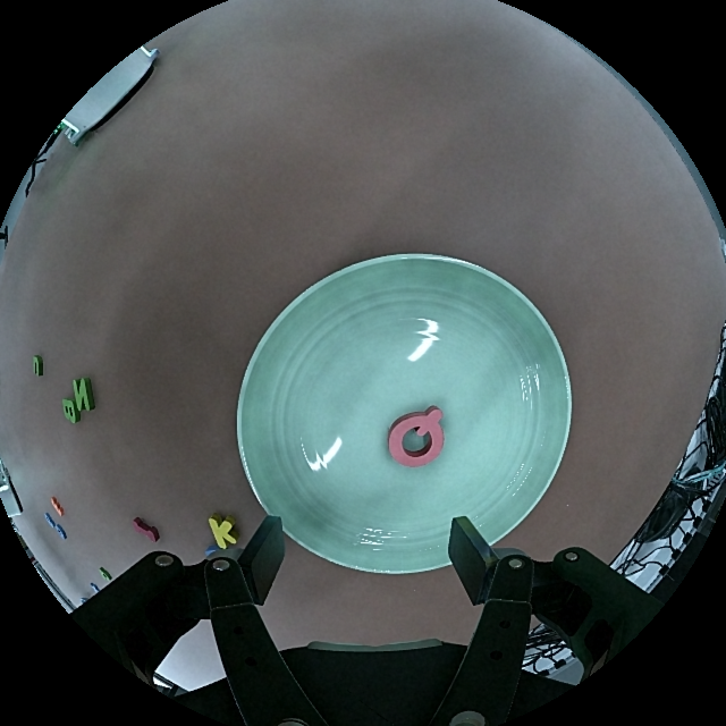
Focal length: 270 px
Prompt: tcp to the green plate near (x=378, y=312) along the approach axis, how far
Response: 0.031 metres more.

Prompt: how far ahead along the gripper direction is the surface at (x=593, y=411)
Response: 0.049 metres along the approach axis.

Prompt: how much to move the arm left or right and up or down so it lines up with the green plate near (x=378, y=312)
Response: Approximately 0.008 metres to the right and 0.109 metres up.

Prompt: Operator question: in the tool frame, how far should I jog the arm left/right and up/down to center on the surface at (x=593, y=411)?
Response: The alignment correction needed for the surface at (x=593, y=411) in the gripper's frame is 0.190 metres to the right and 0.042 metres up.

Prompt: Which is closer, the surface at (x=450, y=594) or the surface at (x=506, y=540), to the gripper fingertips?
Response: The surface at (x=506, y=540) is nearest.

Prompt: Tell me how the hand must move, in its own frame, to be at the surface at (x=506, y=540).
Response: In the end effector's own frame, reaching the surface at (x=506, y=540) takes a move of 0.123 metres to the right, 0.070 metres down and 0.071 metres forward.

